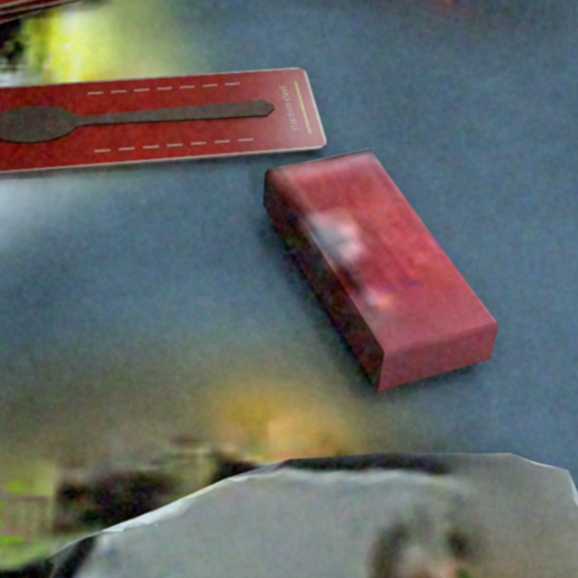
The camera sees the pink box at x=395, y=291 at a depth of 15.1 inches.
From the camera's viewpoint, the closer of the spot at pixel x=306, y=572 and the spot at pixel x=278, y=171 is the spot at pixel x=306, y=572.
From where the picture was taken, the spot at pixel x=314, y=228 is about 15.7 inches away.
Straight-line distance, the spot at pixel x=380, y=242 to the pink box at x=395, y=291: 0.8 inches.
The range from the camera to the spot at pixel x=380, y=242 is 15.6 inches.
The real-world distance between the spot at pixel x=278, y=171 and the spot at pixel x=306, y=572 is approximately 5.8 inches.
